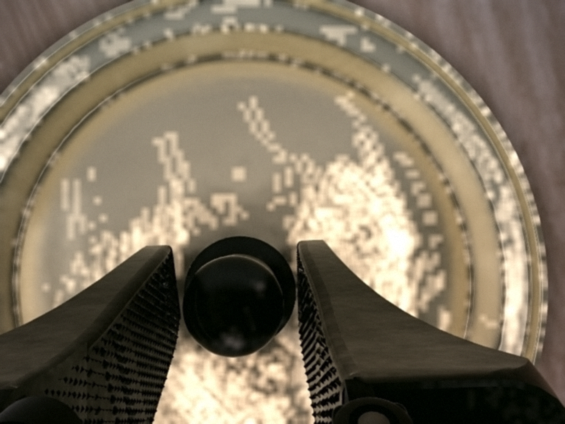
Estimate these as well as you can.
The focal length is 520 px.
### Tell me the distance between the camera and the point at (x=352, y=157). [cm] Number only.
14.0

### Estimate depth: the point at (x=288, y=235). [cm] Number only.
13.6

### Say which is nearer to the lens: the point at (x=513, y=179) or the point at (x=43, y=319).
point at (x=43, y=319)

### Work out how far the point at (x=449, y=301) is from the point at (x=180, y=191). [cm] Number only.
8.0

### How far apart, point to point, are the point at (x=288, y=235) and the point at (x=513, y=179), in cm? Number only.
6.3

### How far does the camera sit from the point at (x=180, y=191), in cm? Number only.
13.6

### Looking at this photo, what's the depth of the point at (x=449, y=301), in cm? Number only.
14.4

### From where this photo was taken, how far away is the point at (x=516, y=168), in cm? Number only.
13.8

